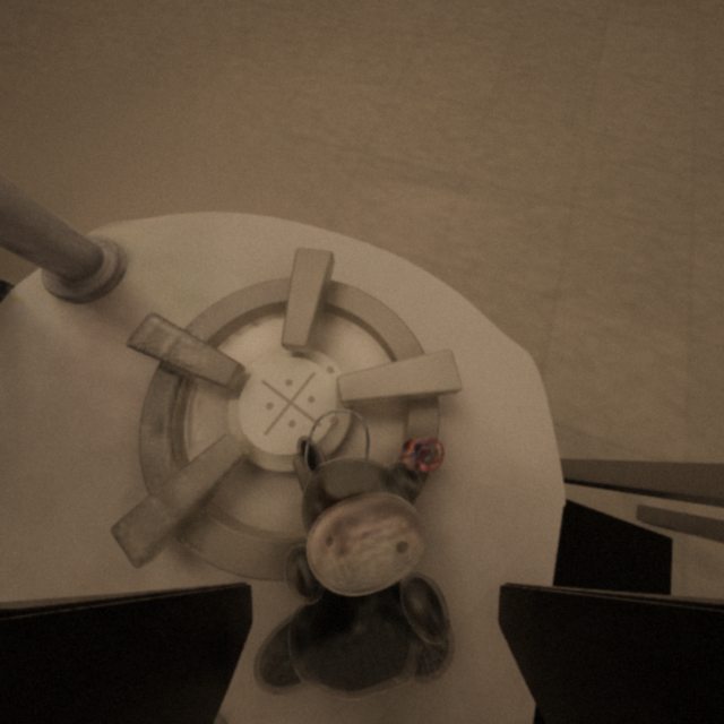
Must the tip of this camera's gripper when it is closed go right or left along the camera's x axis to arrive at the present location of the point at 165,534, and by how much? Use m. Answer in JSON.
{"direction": "left", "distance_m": 0.070}

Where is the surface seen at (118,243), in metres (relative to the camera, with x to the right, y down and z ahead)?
(-0.140, -0.068, 0.164)

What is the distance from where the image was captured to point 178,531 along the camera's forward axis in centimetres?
10.1

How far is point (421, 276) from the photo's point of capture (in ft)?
0.51

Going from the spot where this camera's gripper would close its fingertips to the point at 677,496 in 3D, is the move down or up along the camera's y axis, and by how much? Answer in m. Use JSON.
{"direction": "down", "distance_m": 0.061}

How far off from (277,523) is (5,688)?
3.95 inches

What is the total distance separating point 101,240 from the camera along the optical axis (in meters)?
0.16

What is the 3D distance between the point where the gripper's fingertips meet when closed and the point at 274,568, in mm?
48

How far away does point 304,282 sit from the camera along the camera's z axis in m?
0.12

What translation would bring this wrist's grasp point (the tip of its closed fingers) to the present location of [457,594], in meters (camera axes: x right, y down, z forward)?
(0.034, 0.026, 0.034)

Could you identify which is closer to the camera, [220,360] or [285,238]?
[220,360]

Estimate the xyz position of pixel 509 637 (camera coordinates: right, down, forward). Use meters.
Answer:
(0.037, 0.068, 0.070)

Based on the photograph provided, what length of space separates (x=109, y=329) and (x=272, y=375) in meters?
0.10

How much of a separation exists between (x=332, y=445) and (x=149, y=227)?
0.17m

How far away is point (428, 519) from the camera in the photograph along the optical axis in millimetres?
118

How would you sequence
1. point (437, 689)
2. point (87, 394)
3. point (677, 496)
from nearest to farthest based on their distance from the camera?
point (437, 689) < point (87, 394) < point (677, 496)

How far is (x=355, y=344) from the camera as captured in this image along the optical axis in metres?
0.14

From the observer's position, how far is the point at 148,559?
96 millimetres

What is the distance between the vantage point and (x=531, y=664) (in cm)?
6.1

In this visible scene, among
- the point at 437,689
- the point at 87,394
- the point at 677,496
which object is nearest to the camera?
the point at 437,689

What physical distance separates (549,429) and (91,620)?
0.493 feet

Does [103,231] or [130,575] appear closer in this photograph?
[130,575]

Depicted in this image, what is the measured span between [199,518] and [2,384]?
0.13 metres

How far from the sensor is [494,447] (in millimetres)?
127

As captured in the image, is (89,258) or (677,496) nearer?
(89,258)

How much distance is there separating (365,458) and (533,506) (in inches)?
3.30

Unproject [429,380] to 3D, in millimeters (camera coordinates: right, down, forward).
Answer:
(26, 7, 111)
